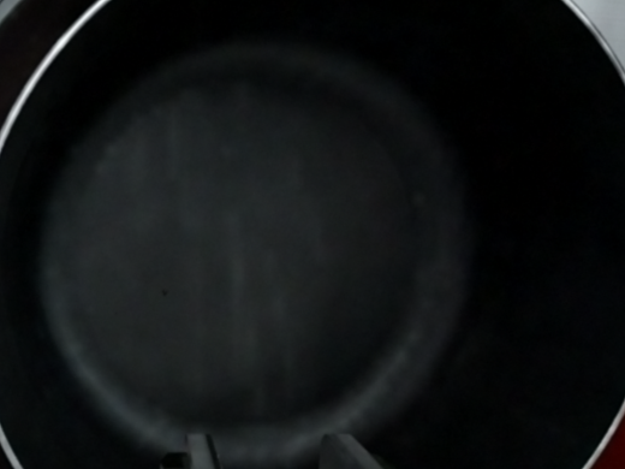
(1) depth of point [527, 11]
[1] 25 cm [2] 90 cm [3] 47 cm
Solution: 1
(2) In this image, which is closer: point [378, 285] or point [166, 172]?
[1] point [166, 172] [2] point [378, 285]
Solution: 1
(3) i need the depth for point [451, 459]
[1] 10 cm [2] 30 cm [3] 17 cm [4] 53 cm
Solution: 2
